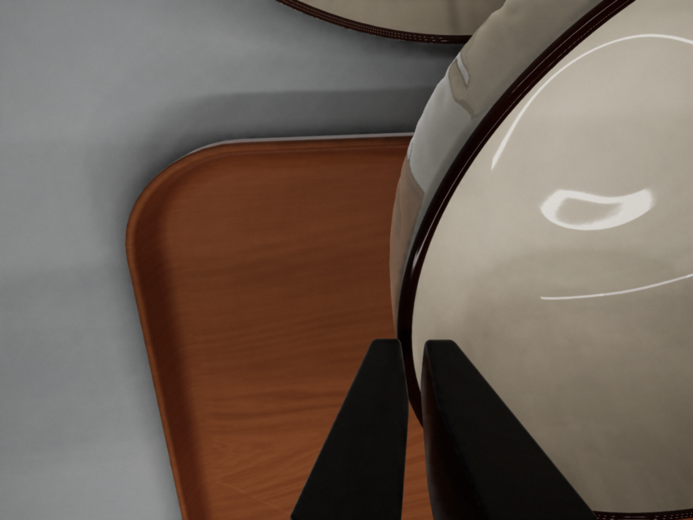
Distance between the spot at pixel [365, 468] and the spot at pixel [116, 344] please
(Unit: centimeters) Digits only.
16.1
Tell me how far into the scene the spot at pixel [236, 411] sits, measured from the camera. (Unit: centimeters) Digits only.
23.0
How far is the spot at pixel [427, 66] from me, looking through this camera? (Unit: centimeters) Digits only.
16.9
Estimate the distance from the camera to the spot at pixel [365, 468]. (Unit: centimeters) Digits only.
6.7
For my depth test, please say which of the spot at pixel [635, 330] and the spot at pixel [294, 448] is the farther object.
spot at pixel [294, 448]
